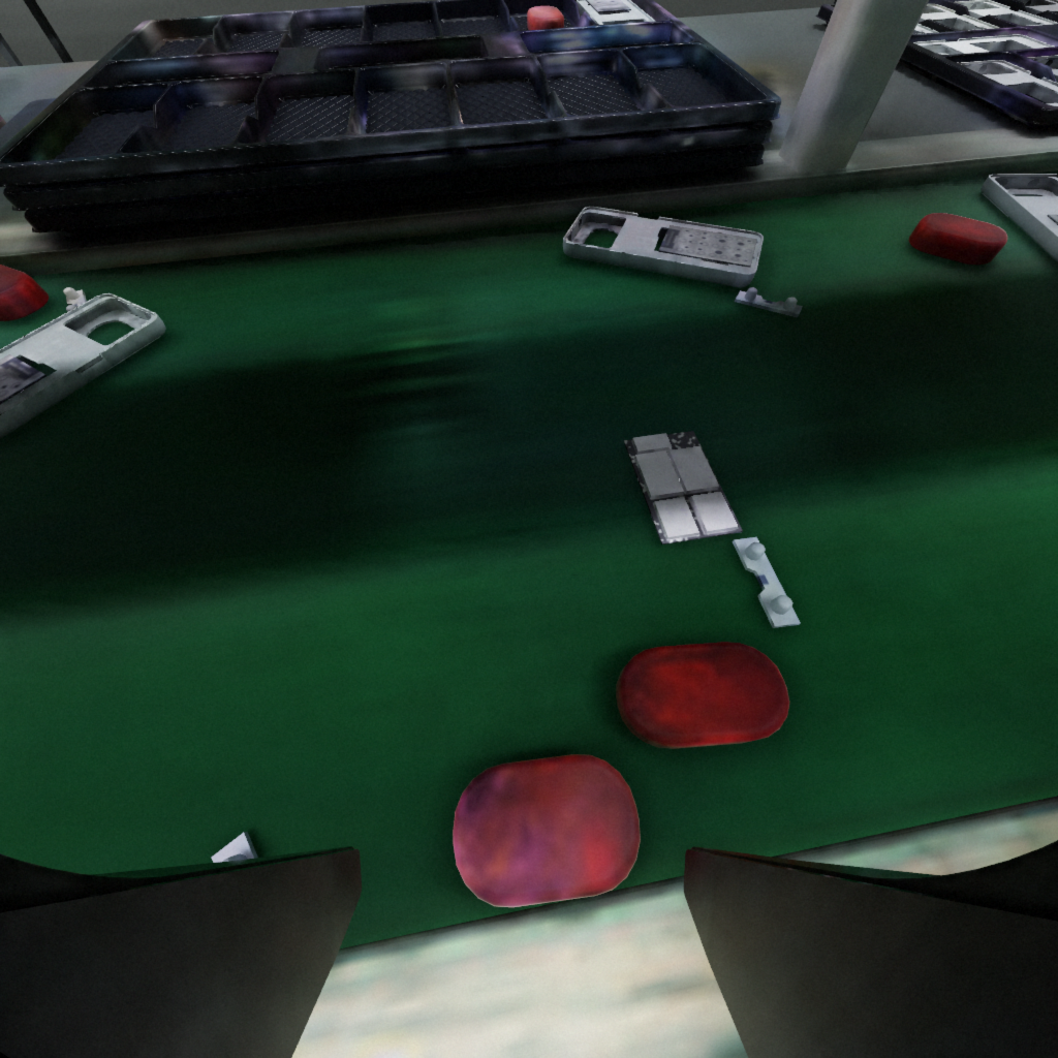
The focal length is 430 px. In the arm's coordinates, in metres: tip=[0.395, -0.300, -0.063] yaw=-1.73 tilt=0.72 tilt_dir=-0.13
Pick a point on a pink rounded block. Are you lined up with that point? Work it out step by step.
Pink rounded block: pixel (576, 837)
Going straight down, the gripper lands at: (527, 854)
Gap right in the image ≈ 0.015 m
Gap up in the image ≈ 0.005 m
Image right, in the arm's axes = (cos(yaw), sin(yaw)) = (cos(-1.73), sin(-1.73)) = (-0.159, -0.987)
Image up, in the arm's axes = (-sin(yaw), cos(yaw)) = (0.987, -0.159)
Move = gap right × image right + gap up × image up = 0.015 × (-0.159, -0.987) + 0.005 × (0.987, -0.159) = (0.003, -0.016) m
Goal = tip + move = (0.395, -0.300) + (0.003, -0.016) = (0.398, -0.316) m
Length of the move = √(0.003² + (-0.016)²) = 0.016 m
Lined up (within 0.02 m)? 0.016 < 0.02, so yes
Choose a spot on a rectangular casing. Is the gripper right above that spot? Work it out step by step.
Rectangular casing: pixel (42, 346)
Going straight down, the gripper lands at: (527, 854)
Gap right in the image ≈ -0.298 m
Gap up in the image ≈ 0.251 m
Image right, in the arm's axes = (cos(yaw), sin(yaw)) = (cos(-1.73), sin(-1.73)) = (-0.159, -0.987)
Image up, in the arm's axes = (-sin(yaw), cos(yaw)) = (0.987, -0.159)
Move = gap right × image right + gap up × image up = -0.298 × (-0.159, -0.987) + 0.251 × (0.987, -0.159) = (0.295, 0.254) m
Goal = tip + move = (0.395, -0.300) + (0.295, 0.254) = (0.690, -0.046) m
Length of the move = √(0.295² + 0.254²) = 0.389 m
Lined up (within 0.02 m)? 0.389 ≥ 0.02, so no
